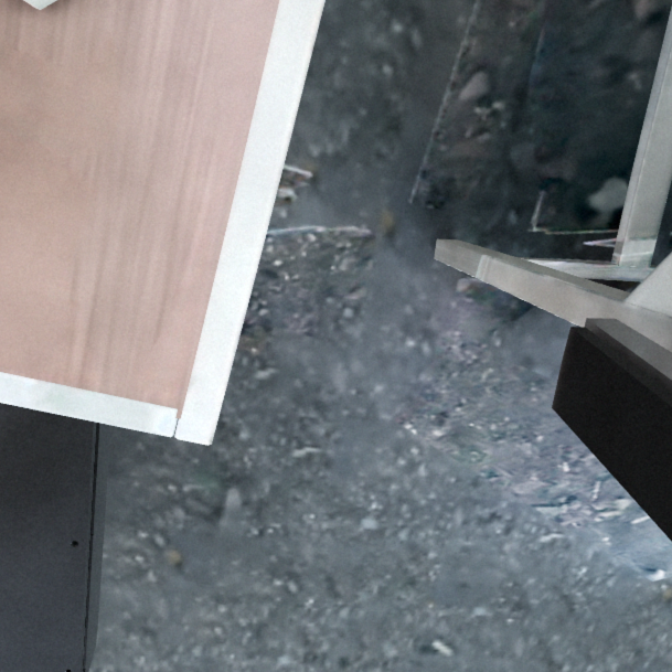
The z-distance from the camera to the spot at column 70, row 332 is 368 millimeters.
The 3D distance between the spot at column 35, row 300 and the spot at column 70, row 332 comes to 25 millimeters.
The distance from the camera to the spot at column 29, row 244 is 352 millimeters.
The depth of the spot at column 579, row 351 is 84 millimeters.
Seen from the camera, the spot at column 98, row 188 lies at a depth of 351 millimeters.
